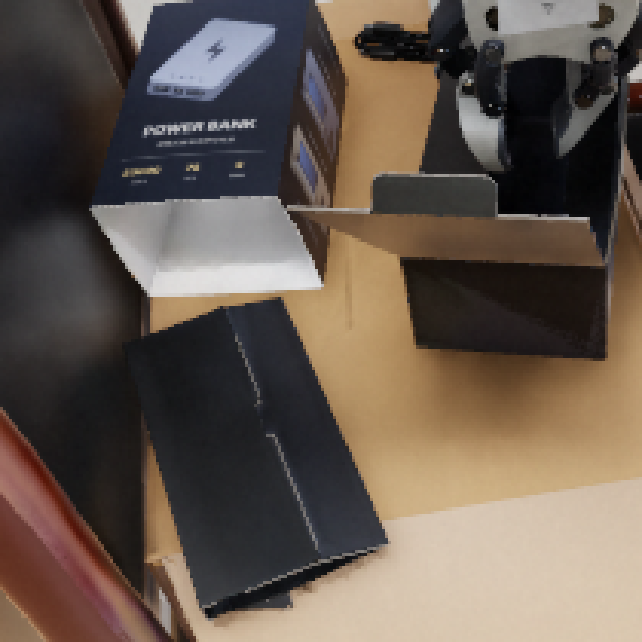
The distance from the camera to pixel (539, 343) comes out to 56.8 centimeters.
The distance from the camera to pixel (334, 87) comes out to 70.2 centimeters.
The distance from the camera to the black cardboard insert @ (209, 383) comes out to 58.3 centimeters.
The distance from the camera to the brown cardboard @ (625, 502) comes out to 52.2 centimeters.
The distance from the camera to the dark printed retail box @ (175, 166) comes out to 60.2 centimeters.
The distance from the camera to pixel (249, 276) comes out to 64.2 centimeters.
